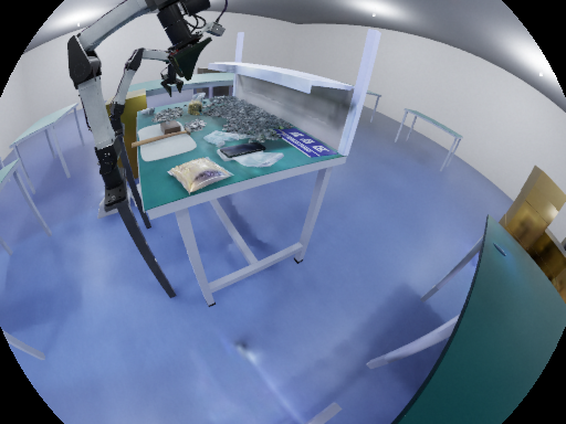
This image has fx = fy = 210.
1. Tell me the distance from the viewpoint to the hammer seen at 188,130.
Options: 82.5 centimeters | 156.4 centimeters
82.5 centimeters
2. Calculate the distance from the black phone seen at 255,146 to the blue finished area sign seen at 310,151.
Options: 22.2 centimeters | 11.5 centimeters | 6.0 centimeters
22.2 centimeters
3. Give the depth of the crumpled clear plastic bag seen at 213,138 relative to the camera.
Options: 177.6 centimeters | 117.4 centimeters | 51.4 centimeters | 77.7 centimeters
77.7 centimeters
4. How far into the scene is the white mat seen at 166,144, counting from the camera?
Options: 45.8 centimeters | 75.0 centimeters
75.0 centimeters
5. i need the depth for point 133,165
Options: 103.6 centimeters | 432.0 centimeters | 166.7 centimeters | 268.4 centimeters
166.7 centimeters
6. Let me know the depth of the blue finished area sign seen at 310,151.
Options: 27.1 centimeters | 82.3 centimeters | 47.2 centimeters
82.3 centimeters
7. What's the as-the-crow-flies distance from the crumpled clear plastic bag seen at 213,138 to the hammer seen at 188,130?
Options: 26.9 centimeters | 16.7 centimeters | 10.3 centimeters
16.7 centimeters
